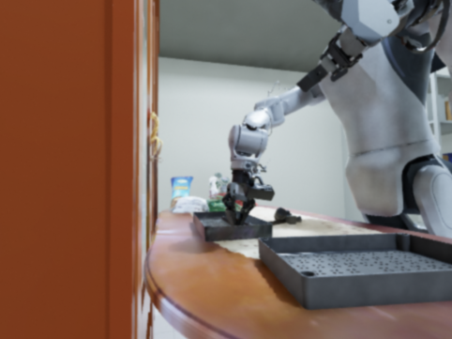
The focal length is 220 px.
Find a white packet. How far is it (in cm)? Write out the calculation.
Location: (185, 204)
Endpoints: (175, 204), (208, 204)
Apparent span = 208 - 175 = 33 px
Real span: about 15.4 cm
Depth = focal length * real span / apparent span = 220 * 15.4 / 33 = 102.7 cm
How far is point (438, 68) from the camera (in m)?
0.704
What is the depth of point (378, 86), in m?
0.620
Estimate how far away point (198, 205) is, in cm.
101.1
